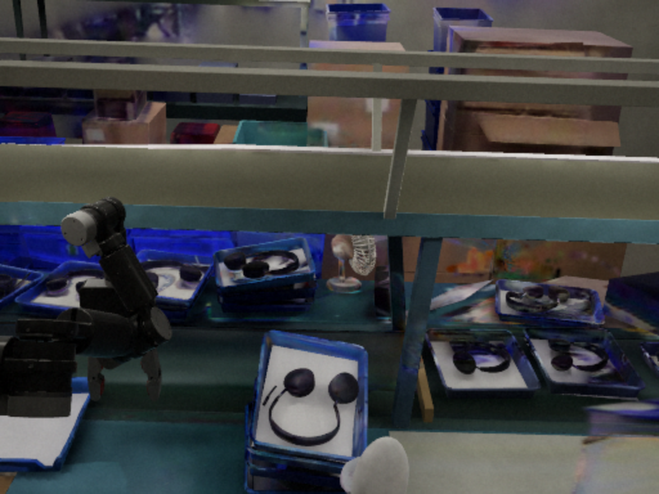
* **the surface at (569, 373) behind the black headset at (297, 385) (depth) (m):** 0.44
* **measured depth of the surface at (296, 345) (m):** 1.68
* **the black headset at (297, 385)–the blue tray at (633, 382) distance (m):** 0.93
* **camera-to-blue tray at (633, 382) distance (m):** 1.93
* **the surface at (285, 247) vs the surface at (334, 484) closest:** surface at (334, 484)
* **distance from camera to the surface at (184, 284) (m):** 2.30
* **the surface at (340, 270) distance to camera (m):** 2.41
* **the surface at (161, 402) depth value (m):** 1.82
